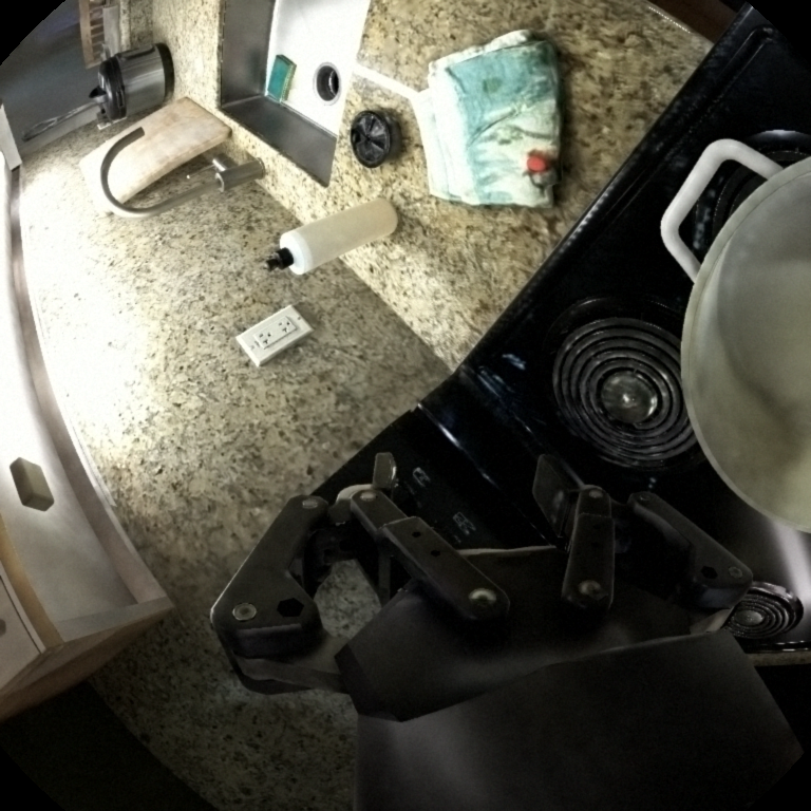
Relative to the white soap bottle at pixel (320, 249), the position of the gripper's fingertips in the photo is lower.
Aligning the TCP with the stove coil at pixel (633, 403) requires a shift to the right.
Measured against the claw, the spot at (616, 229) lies right.
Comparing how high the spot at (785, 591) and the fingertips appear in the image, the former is lower.
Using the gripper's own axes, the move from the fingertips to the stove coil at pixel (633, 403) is 8.4 inches right, 0.7 inches down and 6.5 inches forward.
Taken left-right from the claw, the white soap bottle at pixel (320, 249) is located 5.3 inches left.
